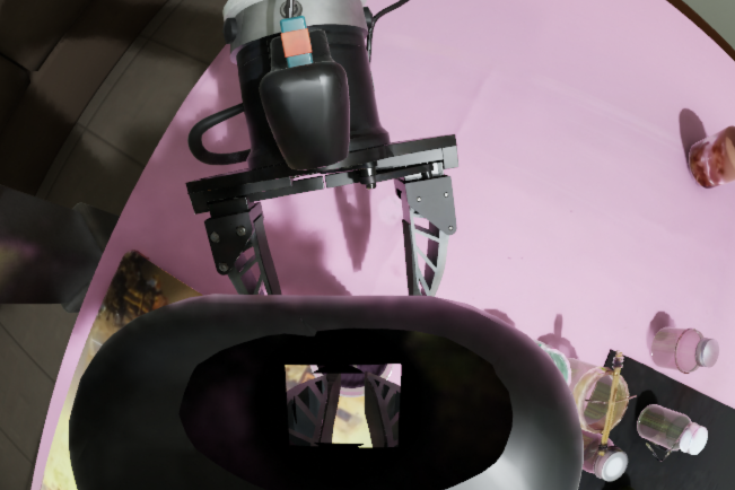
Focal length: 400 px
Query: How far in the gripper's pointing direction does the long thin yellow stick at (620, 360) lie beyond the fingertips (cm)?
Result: 7.8 cm
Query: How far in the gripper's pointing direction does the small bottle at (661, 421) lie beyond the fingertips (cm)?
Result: 9.2 cm
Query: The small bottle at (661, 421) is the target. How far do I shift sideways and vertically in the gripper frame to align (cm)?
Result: right: 30.6 cm, down: 12.8 cm
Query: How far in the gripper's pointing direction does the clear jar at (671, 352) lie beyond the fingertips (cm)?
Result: 11.7 cm
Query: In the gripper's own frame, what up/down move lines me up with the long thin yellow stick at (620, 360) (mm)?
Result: down: 40 mm
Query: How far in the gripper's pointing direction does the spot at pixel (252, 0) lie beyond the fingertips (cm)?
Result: 2.3 cm
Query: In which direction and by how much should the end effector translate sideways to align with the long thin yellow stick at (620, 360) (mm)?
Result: right: 210 mm
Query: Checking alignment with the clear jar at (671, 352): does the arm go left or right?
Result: right
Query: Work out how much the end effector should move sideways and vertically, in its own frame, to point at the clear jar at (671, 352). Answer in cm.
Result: right: 31.7 cm, down: 6.4 cm
